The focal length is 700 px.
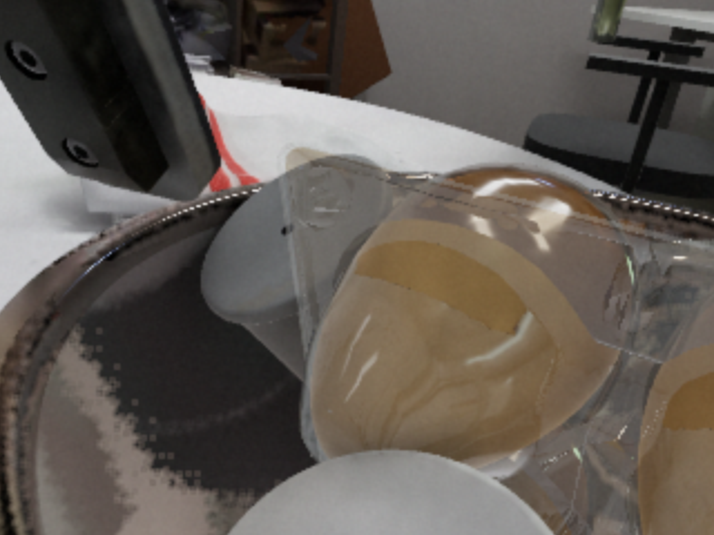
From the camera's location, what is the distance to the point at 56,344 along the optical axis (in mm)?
103

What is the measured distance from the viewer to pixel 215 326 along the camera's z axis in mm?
159

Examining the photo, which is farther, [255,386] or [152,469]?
[255,386]

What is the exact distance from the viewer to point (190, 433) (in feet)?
0.485

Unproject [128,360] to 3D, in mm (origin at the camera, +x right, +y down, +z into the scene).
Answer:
(-44, 18, 129)

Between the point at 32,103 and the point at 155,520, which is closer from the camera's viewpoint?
the point at 32,103

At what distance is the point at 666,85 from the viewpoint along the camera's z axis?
1.503 metres

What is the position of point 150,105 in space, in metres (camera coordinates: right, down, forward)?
(-0.025, -0.020, 0.085)

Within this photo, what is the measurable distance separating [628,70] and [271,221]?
4.930 feet

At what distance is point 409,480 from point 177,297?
0.080m

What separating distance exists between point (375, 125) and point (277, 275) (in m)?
0.484

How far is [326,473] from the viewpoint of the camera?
8.7 cm

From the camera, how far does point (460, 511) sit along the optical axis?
0.079 m

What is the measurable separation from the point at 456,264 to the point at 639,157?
158.6 cm

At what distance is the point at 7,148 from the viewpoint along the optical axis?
43.2 centimetres

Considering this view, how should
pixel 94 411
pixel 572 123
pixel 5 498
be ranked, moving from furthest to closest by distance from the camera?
pixel 572 123 > pixel 94 411 > pixel 5 498

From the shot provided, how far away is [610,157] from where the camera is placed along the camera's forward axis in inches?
65.47

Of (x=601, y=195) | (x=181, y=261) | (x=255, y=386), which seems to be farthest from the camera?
(x=601, y=195)

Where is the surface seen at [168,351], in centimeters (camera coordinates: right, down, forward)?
(-4.0, 1.8, 14.4)

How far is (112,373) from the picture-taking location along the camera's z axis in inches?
4.84

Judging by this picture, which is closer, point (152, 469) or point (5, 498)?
point (5, 498)

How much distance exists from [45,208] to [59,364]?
27.5 cm
